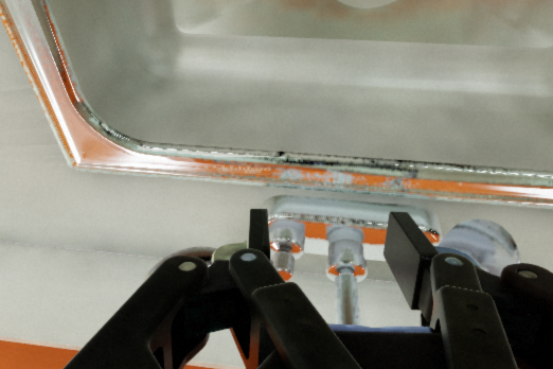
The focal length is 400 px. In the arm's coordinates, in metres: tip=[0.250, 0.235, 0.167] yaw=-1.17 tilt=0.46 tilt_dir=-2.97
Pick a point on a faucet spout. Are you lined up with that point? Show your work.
Faucet spout: pixel (346, 304)
Going straight down, the gripper lands at: (325, 4)
Offset right in the image ≈ 0.034 m
Offset up in the image ≈ -0.134 m
Image right, in the arm's axes = (cos(yaw), sin(yaw)) = (cos(-1.17), sin(-1.17)) = (0.390, -0.921)
Image up, in the arm's axes = (-sin(yaw), cos(yaw)) = (0.921, 0.390)
Move = offset right × image right + offset up × image up = 0.034 × (0.390, -0.921) + (-0.134) × (0.921, 0.390) = (-0.110, -0.084) m
Goal = tip + move = (0.250, 0.235) + (-0.110, -0.084) = (0.140, 0.151) m
Length of the move = √((-0.110)² + (-0.084)²) = 0.138 m
Lined up (within 0.02 m)? 0.138 ≥ 0.02, so no
